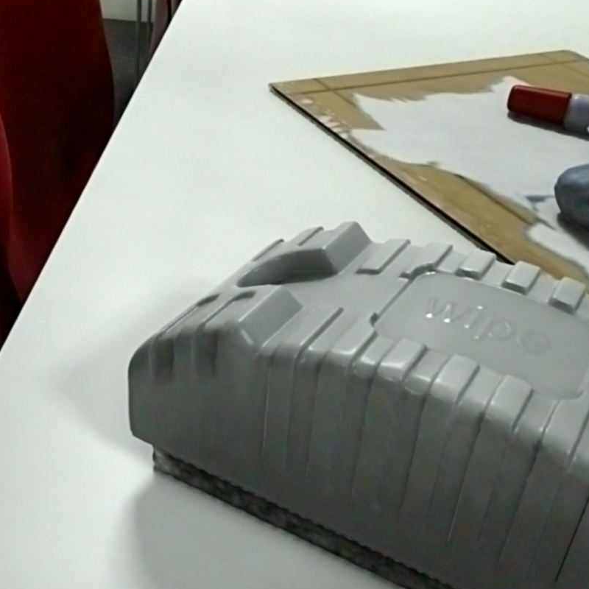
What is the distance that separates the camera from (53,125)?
0.83 metres

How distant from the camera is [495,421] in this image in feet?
0.44

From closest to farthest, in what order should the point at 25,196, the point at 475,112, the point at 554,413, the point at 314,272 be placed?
the point at 554,413, the point at 314,272, the point at 475,112, the point at 25,196

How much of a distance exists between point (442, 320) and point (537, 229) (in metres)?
0.16

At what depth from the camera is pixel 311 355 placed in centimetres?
15.2

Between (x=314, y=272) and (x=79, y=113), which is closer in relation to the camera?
(x=314, y=272)

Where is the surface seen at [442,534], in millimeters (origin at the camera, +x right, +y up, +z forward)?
(28, -46, 152)

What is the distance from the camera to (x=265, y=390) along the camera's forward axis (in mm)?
160

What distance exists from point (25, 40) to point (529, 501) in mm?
711

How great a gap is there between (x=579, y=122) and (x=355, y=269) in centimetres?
24.8

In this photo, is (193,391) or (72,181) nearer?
(193,391)

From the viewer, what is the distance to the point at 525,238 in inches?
11.67

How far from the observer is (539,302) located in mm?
167

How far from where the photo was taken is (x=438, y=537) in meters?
0.15

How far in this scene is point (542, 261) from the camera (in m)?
0.28

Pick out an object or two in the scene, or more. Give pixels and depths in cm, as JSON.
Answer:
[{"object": "grey whiteboard eraser", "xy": [516, 376], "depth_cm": 14.6}]

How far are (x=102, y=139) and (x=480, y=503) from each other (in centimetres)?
82.8

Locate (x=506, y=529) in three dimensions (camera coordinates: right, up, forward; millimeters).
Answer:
(38, -43, 144)
